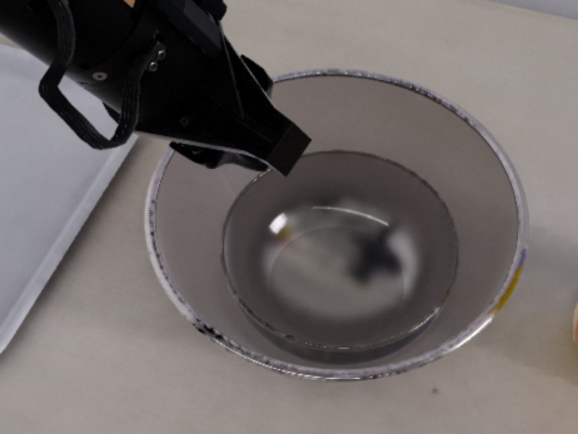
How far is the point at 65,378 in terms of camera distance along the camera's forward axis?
0.507 meters

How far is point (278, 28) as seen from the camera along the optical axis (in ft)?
2.251

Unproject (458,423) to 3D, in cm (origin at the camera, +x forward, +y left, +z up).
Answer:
(48.6, -9.7, -11.9)

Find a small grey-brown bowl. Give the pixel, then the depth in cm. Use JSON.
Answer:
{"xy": [378, 262], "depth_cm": 52.3}

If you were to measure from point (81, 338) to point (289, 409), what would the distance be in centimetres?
13.9

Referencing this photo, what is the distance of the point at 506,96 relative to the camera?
2.085ft

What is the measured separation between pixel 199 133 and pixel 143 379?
19.6 cm

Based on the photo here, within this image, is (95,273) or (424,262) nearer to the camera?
(424,262)

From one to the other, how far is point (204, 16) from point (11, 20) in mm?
92

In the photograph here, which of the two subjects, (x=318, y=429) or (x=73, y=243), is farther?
(x=73, y=243)

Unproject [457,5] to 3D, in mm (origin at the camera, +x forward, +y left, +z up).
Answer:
(697, -139, 175)

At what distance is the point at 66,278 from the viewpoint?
0.549m

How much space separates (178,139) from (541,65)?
1.250ft

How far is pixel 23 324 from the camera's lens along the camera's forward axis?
0.529 m

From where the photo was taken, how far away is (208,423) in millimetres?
489

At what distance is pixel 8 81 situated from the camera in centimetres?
65.3

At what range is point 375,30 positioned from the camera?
681 mm

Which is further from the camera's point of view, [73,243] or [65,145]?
[65,145]
